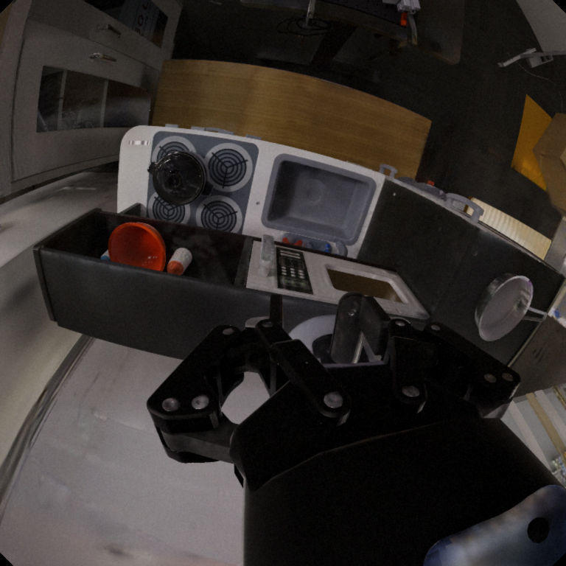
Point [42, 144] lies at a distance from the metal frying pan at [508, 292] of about 1.10 m.
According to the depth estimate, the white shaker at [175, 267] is 0.41 m from the camera.
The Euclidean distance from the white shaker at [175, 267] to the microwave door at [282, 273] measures 0.18 m.
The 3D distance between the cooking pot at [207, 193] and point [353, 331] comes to 0.46 m.
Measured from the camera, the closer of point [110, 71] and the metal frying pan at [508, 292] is the metal frying pan at [508, 292].
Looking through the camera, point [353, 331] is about 0.22 m away.
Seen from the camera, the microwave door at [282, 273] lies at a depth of 0.37 m.
